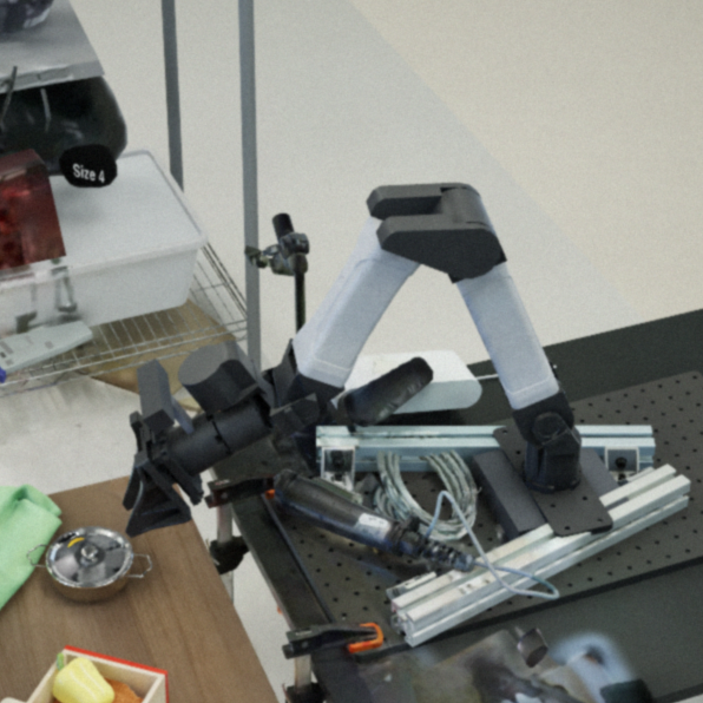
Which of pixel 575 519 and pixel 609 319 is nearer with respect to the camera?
pixel 575 519

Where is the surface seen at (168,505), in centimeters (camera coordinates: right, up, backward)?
(-20.1, -16.9, -210.3)

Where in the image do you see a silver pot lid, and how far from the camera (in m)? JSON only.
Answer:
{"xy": [97, 565], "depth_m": 2.170}

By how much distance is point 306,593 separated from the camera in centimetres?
213.7

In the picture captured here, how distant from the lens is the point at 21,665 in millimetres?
2091

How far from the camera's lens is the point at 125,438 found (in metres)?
3.541

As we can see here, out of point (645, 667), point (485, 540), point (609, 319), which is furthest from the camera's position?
point (609, 319)

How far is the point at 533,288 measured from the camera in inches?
155.53

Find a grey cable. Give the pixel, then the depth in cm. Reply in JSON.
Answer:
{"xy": [486, 560], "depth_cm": 204.5}

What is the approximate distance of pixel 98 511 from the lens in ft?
7.528

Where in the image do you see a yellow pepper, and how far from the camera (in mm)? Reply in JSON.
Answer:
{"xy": [79, 678], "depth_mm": 1937}

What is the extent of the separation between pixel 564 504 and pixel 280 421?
0.355 m

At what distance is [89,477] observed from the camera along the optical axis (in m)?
3.451

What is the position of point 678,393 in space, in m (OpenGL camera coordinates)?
(0.411, -0.053, -2.416)

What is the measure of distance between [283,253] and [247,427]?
0.995 ft

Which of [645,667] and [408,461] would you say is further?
[408,461]

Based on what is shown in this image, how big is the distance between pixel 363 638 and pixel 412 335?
1.797 metres

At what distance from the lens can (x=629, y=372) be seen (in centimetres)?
247.1

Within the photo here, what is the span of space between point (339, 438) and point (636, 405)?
386mm

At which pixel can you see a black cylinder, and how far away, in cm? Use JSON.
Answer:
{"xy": [340, 517], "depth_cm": 215.3}

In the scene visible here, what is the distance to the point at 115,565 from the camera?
2174 millimetres
